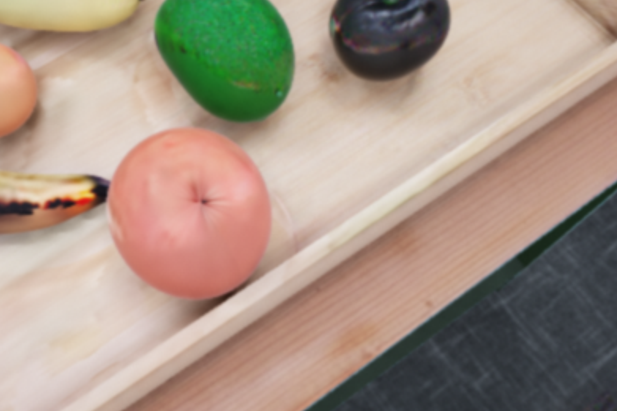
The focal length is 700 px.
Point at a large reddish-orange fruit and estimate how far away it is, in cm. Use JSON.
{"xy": [212, 207], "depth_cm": 29.1}
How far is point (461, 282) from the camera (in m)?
0.340
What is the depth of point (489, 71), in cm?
38.9
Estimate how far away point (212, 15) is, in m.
0.341
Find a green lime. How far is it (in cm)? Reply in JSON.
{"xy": [215, 38], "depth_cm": 33.9}
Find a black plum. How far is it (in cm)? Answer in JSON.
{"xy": [415, 10], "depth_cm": 33.9}
